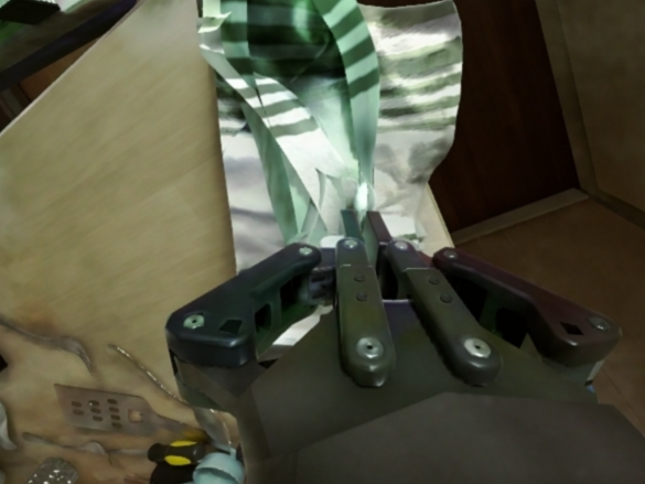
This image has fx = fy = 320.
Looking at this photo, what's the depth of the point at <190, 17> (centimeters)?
Looks like 22.1 cm.
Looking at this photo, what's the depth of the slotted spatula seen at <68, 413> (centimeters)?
Looks like 45.6 cm.
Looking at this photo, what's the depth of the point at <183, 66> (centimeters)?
Looks like 23.6 cm.
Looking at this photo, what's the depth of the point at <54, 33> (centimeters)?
Looks like 33.4 cm.
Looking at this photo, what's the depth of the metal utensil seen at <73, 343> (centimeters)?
Looks like 40.5 cm.
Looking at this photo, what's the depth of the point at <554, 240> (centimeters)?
Looks like 88.3 cm.
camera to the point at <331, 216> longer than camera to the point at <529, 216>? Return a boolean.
False
